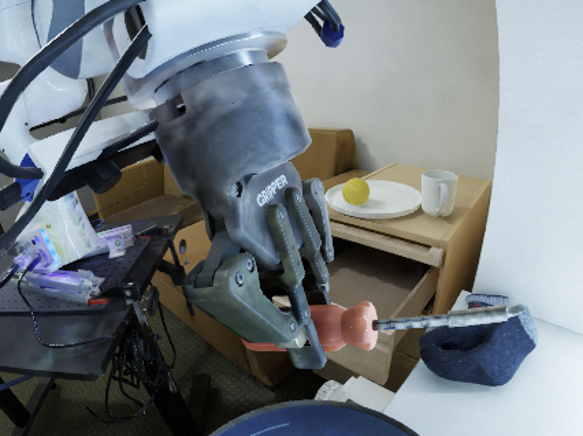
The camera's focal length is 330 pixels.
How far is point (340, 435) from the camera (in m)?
0.224
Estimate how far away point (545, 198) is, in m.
0.287
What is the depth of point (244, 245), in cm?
14.9
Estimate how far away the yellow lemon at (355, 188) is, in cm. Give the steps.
Physical size ≈ 6.7 cm
Edges: (355, 177), (355, 204)
Size in pixels = 204 − 177 = 27 px
Distance = focal length × physical size / size in pixels = 330 × 6.7 / 27 = 81.9 cm
